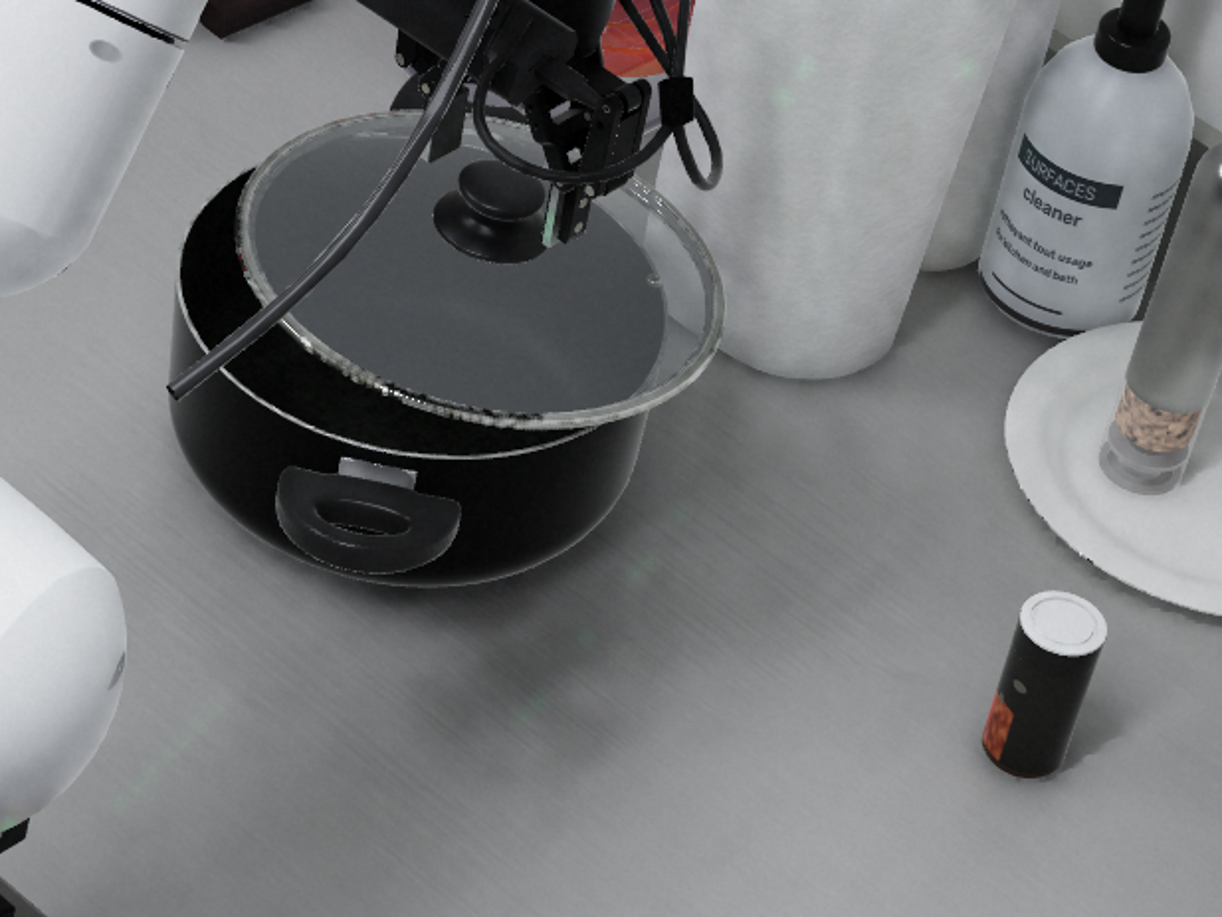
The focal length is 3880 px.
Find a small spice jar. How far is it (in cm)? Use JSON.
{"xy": [1026, 725], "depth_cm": 182.6}
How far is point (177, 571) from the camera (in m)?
1.86
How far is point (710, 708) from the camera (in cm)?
185.4
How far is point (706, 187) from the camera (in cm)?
168.1
